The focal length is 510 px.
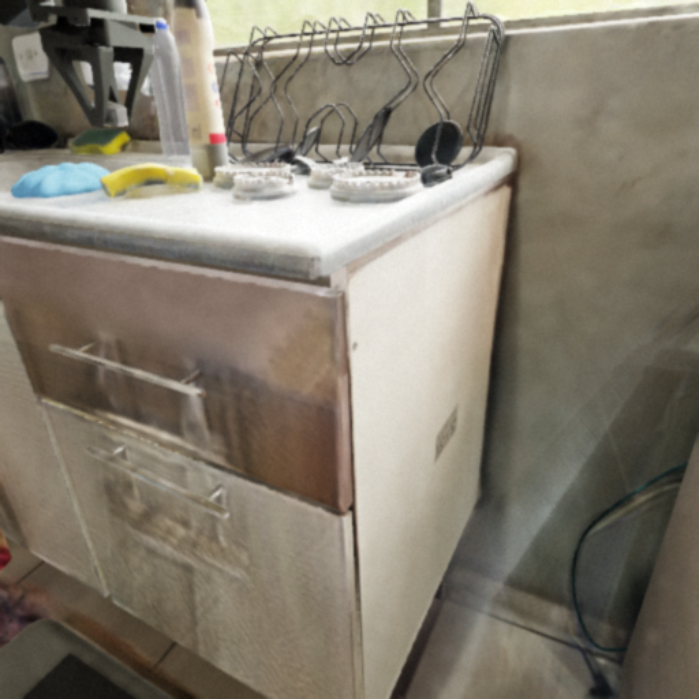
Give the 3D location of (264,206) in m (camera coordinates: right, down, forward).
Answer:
(-0.083, -0.138, 0.497)

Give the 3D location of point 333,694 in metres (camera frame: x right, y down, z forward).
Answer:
(-0.018, 0.405, 0.603)

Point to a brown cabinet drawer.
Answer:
(146, 363)

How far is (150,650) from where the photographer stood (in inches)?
41.22

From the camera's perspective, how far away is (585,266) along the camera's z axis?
0.759 metres

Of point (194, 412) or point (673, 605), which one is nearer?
point (194, 412)

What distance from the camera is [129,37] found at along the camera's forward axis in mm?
503

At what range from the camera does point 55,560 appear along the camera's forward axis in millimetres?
887

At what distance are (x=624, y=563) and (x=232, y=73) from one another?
1.127 metres

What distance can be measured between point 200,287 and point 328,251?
15.7cm

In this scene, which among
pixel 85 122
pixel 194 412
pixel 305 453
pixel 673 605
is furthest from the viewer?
pixel 85 122

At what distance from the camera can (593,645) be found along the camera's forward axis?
3.235 ft

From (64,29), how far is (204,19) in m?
0.156

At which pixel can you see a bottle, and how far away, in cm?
[190,48], 59.2 cm

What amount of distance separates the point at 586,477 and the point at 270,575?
599 millimetres

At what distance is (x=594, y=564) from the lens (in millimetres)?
958

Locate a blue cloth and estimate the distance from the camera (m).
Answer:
(44, 184), 0.573 m

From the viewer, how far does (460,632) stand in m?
1.063

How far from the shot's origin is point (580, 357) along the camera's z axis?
2.676 ft

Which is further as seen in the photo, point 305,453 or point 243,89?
point 243,89
